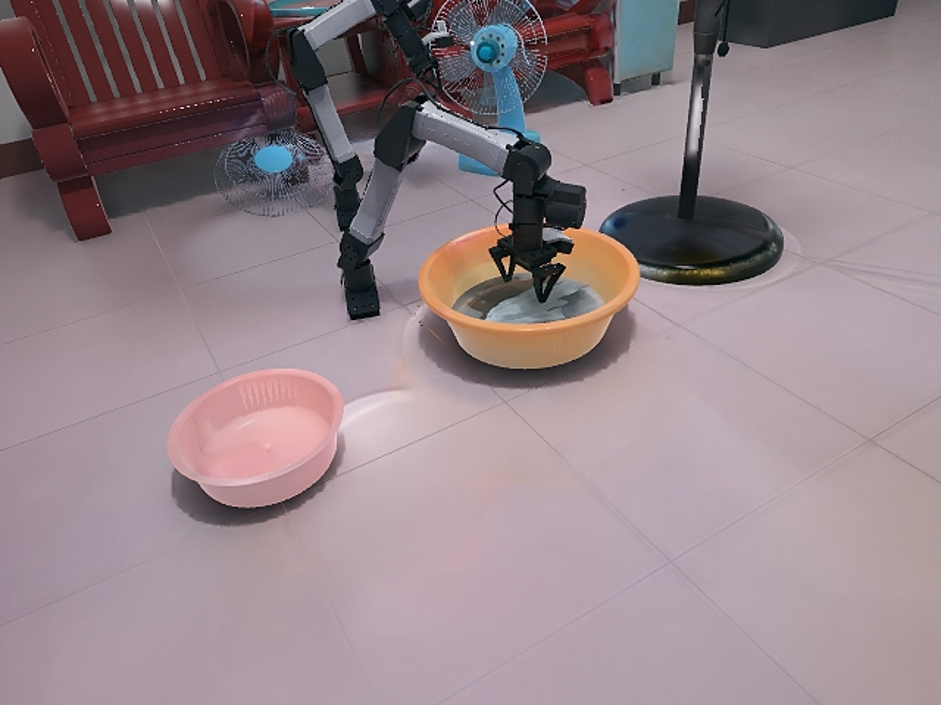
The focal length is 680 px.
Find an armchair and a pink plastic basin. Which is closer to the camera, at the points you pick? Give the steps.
Armchair: at (68, 124), depth ≈ 182.2 cm
Pink plastic basin: at (266, 423), depth ≈ 118.3 cm
Depths: 118.3 < 182.2
Answer: pink plastic basin
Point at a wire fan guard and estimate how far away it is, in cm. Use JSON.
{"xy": [266, 162], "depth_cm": 196.3}
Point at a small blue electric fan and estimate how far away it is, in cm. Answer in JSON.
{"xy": [497, 60], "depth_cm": 197.2}
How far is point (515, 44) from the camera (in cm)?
196.1
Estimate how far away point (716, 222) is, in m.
1.541
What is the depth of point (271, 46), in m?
1.920
